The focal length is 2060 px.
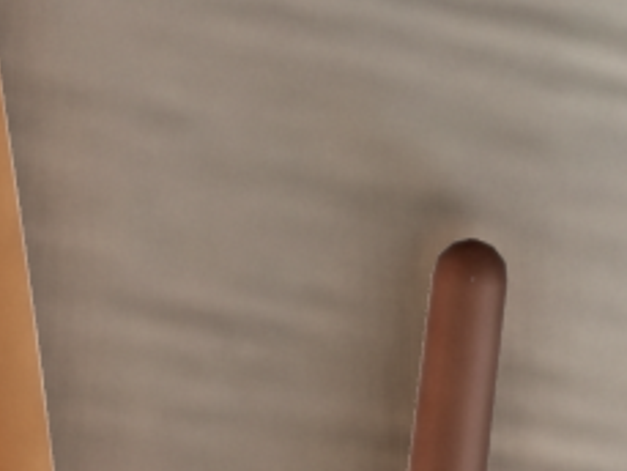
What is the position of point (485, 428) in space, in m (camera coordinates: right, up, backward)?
(0.011, -0.012, -0.129)

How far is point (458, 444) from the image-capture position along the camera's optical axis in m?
0.129

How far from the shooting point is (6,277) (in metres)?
0.121

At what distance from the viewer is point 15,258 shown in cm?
12.2

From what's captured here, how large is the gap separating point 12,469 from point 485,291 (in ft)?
0.101

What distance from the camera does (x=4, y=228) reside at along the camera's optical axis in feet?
0.394

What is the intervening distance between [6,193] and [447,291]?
2.7cm

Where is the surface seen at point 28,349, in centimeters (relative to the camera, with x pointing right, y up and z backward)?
(-1.7, -0.7, -12.4)

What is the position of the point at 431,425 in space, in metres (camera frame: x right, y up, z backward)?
(0.007, -0.012, -0.129)

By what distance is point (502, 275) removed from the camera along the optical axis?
0.127 metres

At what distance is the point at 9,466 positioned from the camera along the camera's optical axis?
125 millimetres

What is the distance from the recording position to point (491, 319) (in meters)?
0.127

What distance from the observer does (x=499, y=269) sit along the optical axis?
0.414ft

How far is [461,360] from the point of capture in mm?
127

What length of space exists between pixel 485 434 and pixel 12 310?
3.1 cm
